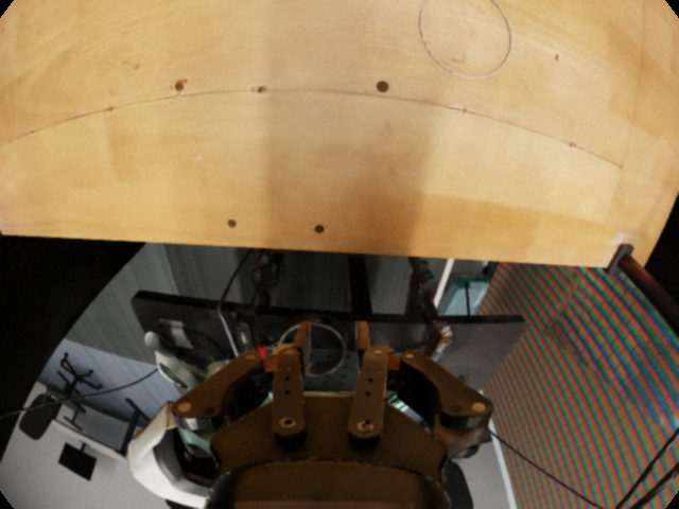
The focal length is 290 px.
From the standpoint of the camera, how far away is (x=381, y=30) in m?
0.159

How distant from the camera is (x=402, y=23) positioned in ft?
0.509

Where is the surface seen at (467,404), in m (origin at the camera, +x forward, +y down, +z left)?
(0.097, 0.061, -0.052)

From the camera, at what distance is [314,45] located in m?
0.165

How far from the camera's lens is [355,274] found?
3.624ft

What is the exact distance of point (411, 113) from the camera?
196 millimetres

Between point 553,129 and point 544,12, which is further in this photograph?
point 553,129

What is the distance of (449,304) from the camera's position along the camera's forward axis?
1345 mm

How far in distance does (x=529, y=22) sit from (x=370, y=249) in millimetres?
258

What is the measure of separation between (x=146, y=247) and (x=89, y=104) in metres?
1.350

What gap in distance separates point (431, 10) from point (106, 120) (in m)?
0.288

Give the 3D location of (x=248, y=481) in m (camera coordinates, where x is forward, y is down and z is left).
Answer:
(0.049, 0.052, 0.021)

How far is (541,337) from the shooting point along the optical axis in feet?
2.750

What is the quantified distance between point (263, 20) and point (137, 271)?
65.32 inches

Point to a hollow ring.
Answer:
(323, 321)

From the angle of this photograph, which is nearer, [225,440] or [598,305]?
[225,440]

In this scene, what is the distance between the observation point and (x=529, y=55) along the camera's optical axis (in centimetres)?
15.8

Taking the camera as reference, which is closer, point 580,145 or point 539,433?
point 580,145
